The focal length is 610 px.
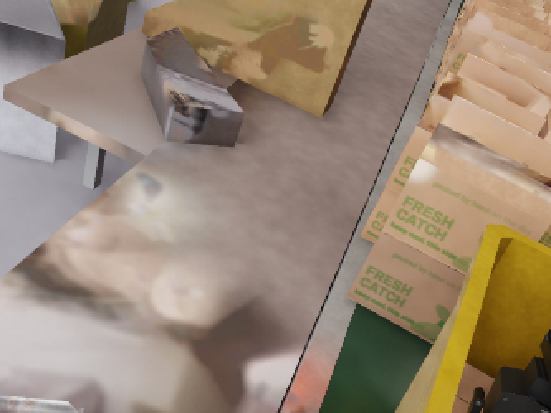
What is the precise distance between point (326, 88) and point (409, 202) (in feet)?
2.148

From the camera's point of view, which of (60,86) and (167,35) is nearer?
(60,86)

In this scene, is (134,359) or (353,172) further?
(353,172)

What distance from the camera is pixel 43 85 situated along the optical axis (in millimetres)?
1184

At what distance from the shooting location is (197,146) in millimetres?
1174

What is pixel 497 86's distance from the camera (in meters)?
1.061

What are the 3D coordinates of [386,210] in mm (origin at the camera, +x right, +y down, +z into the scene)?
(181, 7, 987)

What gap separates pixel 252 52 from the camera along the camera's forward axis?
140.3 centimetres

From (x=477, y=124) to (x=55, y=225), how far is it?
987 millimetres

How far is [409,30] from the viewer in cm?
217.3

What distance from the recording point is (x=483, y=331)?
26.11 inches

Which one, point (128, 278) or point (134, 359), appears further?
point (128, 278)

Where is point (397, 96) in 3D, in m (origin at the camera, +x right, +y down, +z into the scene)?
(0.338, -0.303, 1.661)

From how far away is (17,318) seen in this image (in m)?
0.763

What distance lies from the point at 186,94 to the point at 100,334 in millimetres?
527

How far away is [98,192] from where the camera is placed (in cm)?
154.0

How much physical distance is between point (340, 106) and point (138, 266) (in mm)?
785
